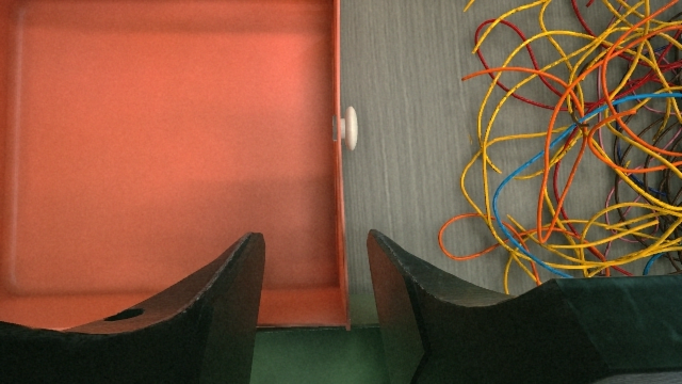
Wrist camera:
### To center the gripper on the red cable located at <650, 78>, go left or right?
right

### How far away along the pointing direction is the red cable located at <650, 78> from the gripper fingertips (m)?
0.085

### The orange cable located at <609, 104>: how far in front of the fingers, along the direction the hand points (m)?
0.053

